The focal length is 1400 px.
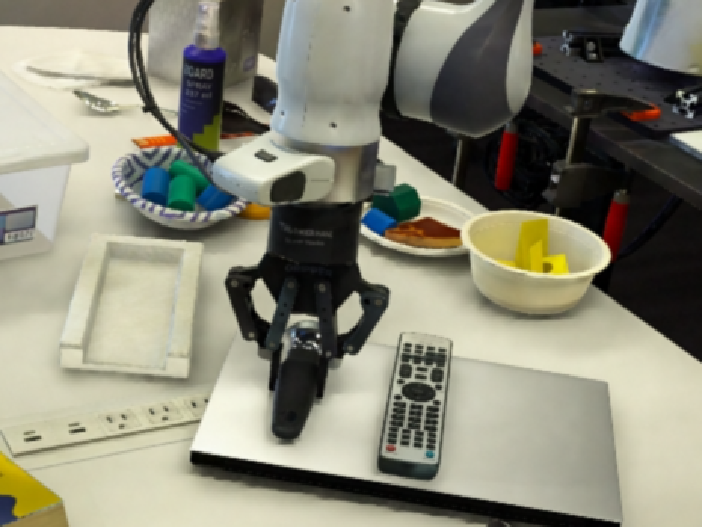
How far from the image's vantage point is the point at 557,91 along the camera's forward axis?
1604mm

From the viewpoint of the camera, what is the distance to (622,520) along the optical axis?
1084 mm

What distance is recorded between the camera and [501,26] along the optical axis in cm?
108.8

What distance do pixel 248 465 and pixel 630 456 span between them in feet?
1.12

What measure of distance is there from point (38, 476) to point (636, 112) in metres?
0.76

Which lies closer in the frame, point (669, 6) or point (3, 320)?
point (3, 320)

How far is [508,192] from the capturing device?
6.101ft

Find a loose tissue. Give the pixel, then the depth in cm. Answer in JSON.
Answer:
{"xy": [73, 70], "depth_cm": 187.8}

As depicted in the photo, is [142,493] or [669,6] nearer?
[142,493]

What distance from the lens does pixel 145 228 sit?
1496mm

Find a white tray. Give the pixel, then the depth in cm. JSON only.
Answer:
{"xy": [151, 302], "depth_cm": 132.9}

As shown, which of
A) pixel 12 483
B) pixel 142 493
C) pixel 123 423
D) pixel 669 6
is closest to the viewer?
pixel 12 483

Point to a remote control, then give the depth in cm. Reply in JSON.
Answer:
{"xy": [403, 455], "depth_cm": 109.3}

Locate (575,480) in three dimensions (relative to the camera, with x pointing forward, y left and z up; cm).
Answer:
(112.3, -18.2, -17.5)

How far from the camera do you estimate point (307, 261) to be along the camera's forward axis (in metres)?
1.10

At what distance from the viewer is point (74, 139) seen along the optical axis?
1.38m

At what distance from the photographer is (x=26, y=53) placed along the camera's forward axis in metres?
1.95

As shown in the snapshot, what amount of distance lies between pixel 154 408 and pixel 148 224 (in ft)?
1.22

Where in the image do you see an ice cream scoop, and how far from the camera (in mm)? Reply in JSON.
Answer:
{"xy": [307, 357], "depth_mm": 1190}

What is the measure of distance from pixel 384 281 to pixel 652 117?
0.34 m

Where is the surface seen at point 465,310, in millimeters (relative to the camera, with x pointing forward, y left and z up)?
(1416, -116, -47)
